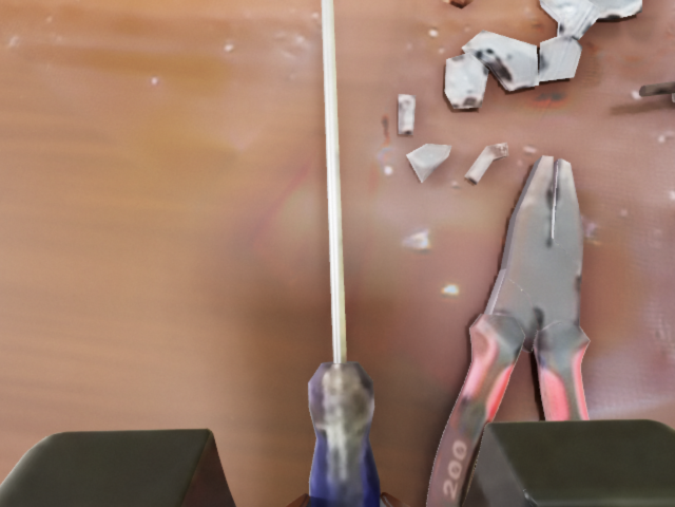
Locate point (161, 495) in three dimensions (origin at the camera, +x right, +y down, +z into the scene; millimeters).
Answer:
(-16, 22, 42)

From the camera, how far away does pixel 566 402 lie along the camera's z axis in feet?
0.609

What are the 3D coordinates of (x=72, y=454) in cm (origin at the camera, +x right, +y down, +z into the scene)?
(-2.7, 2.1, 4.7)

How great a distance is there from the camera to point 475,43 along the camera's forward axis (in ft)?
0.706

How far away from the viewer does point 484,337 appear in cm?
19.0

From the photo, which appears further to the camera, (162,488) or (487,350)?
(487,350)

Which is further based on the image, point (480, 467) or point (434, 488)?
point (434, 488)

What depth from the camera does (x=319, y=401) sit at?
14.1 centimetres

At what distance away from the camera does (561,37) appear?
215 mm

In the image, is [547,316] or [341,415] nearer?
[341,415]

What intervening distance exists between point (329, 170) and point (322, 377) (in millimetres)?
68

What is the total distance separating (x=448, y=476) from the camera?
0.184m

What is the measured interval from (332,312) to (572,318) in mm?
103

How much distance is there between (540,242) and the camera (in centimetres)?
19.6

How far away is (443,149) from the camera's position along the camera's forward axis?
210 millimetres

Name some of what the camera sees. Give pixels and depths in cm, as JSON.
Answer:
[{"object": "blue handled thin screwdriver", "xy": [340, 399], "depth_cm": 13.9}, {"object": "gray shard", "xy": [425, 165], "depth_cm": 21.0}, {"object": "red black pliers", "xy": [536, 298], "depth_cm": 19.3}]

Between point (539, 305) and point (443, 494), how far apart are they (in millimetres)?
83

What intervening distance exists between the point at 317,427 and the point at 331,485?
0.016m
